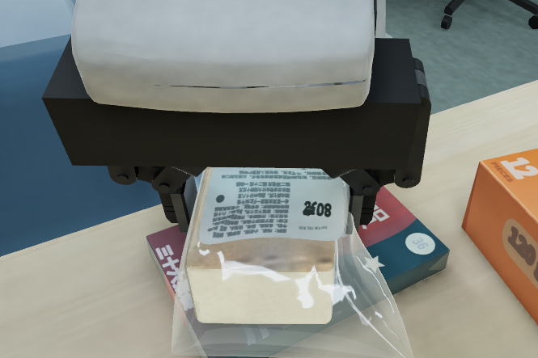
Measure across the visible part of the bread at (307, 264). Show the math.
True size ≈ 8.8 cm
Endpoints: (181, 259), (377, 267)
Size in the image = √((377 − 181)² + (267 − 259)²) = 196 px
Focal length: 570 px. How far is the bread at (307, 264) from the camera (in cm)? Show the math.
Depth = focal length × true size ÷ size in the image = 570 × 8.8 ÷ 196 = 25.6 cm
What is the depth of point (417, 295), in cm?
31.3
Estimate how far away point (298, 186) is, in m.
0.281
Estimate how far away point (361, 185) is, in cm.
26.5
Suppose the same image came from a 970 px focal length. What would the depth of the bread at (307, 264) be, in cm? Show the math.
Depth = focal length × true size ÷ size in the image = 970 × 8.8 ÷ 196 = 43.6 cm
